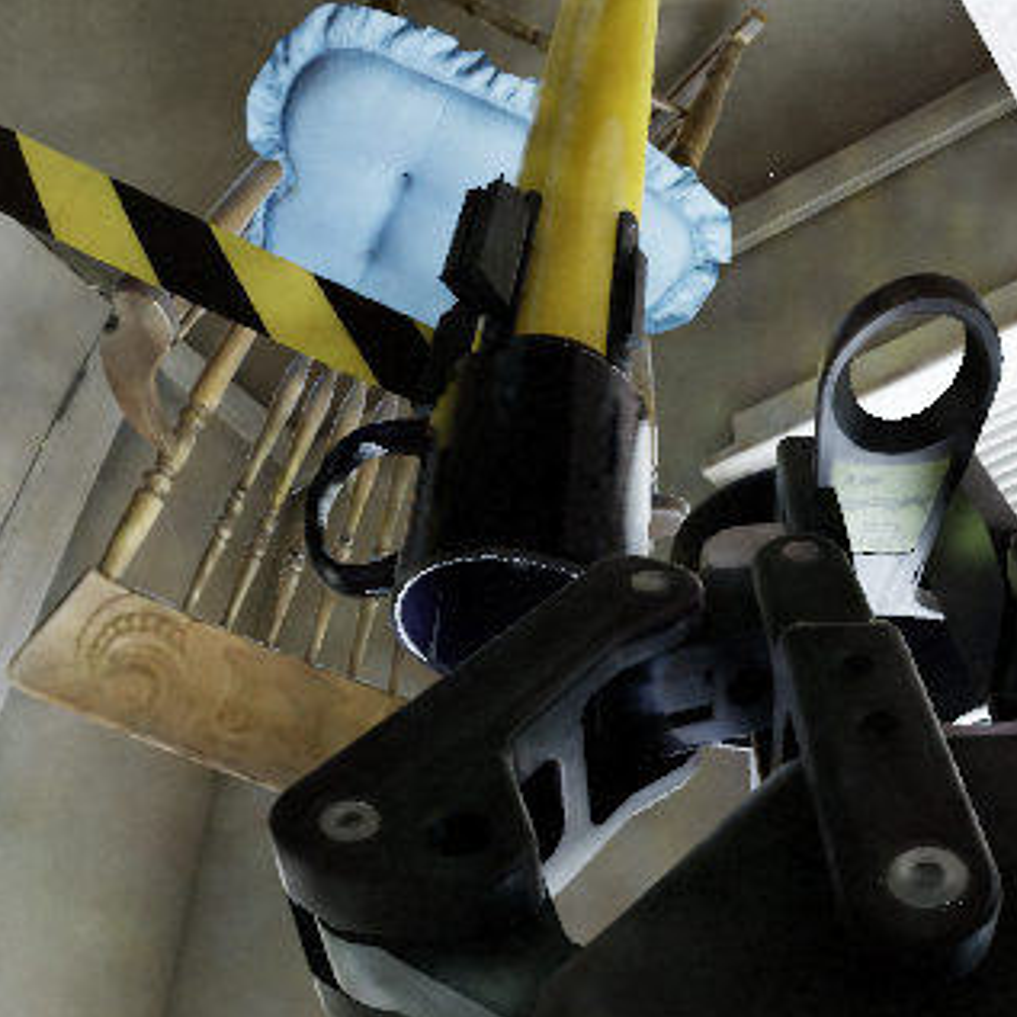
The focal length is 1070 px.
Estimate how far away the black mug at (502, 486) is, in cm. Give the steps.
Physical size ≈ 12.6 cm
Edges: (329, 590), (644, 402)
Size in the image = sqrt((644 - 329)^2 + (590 - 402)^2) = 367 px
Distance = focal length * physical size / size in the image = 1070 * 12.6 / 367 = 36.7 cm
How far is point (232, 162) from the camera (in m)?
1.51
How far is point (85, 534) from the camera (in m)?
1.43
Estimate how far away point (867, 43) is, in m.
1.38
